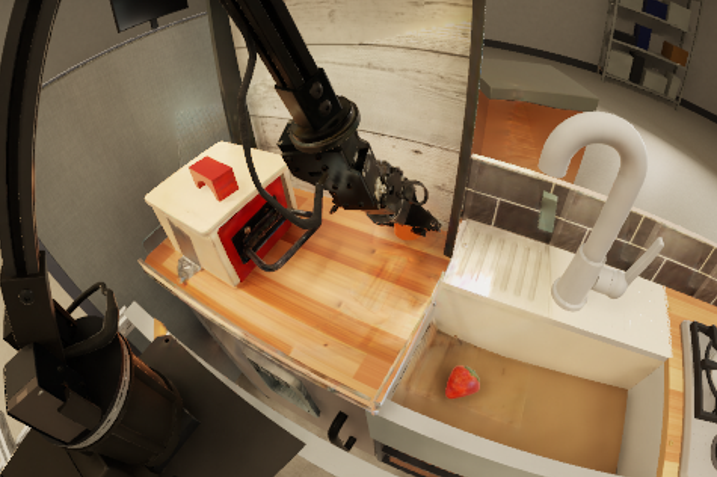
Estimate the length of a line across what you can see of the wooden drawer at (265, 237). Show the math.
True size ≈ 8.0 cm
Edge pixels: (238, 210), (288, 260)
Size in the image = sqrt((288 - 238)^2 + (260 - 210)^2) = 71 px
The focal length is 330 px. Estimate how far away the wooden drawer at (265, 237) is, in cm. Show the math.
Depth = focal length * true size / size in the image = 330 * 8.0 / 71 = 37.2 cm
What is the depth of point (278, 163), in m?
0.396
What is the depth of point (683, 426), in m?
0.194
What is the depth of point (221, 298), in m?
0.378
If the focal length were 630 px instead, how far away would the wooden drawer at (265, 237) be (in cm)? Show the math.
Depth = focal length * true size / size in the image = 630 * 8.0 / 71 = 71.0 cm
